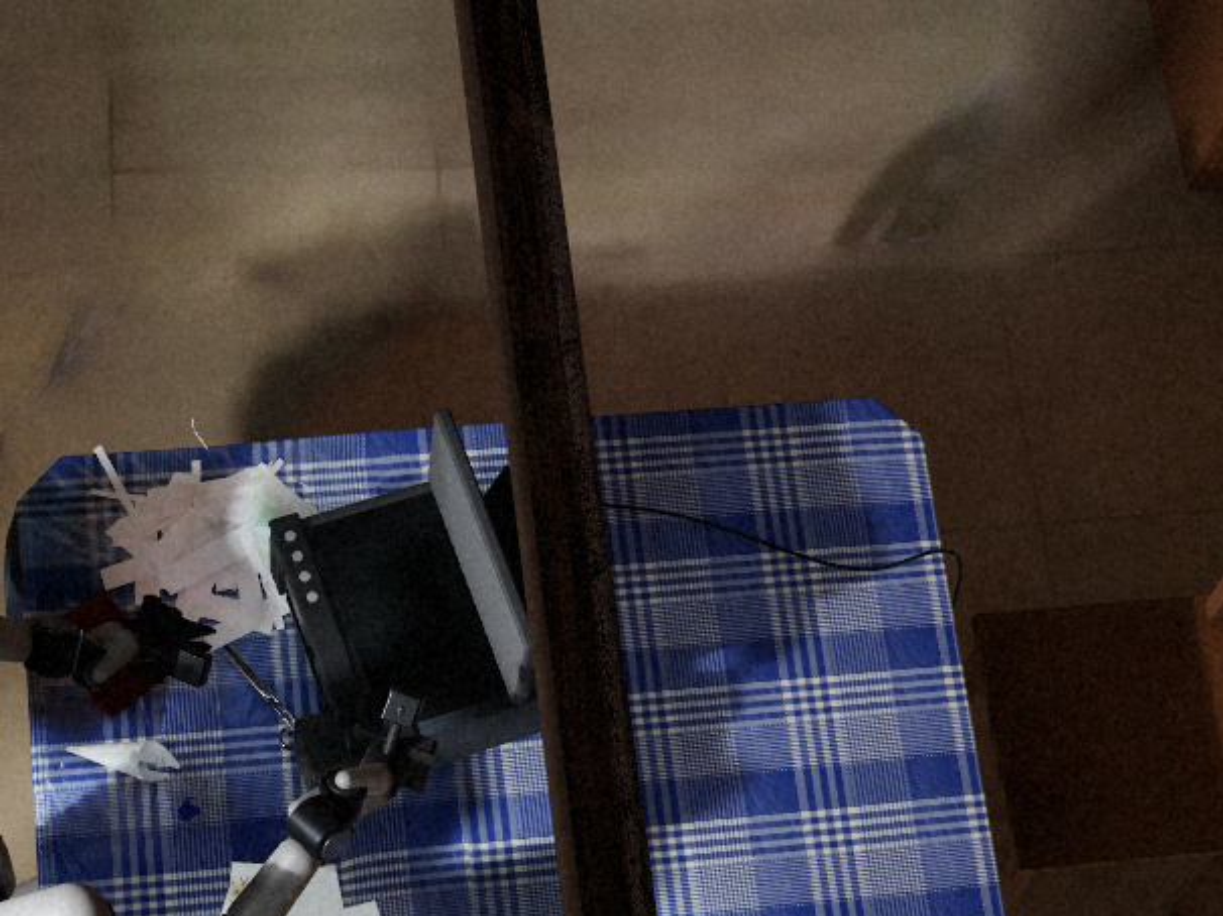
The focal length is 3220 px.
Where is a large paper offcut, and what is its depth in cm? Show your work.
Position in the image: (210, 557)
Endpoints: (161, 584), (251, 536)
Span in the image = √((251 − 161)² + (584 − 536)²) = 102 px
Physical span ≈ 13.5 cm
Distance from the camera = focal length × physical span / span in the image = 3220 × 13.5 / 102 = 426.2 cm
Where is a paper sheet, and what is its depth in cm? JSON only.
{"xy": [329, 886], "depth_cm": 418.5}
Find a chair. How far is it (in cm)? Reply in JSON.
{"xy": [1151, 779], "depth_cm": 470.8}
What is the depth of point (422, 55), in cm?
552.8
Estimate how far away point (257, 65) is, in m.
5.48
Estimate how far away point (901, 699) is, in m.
4.40
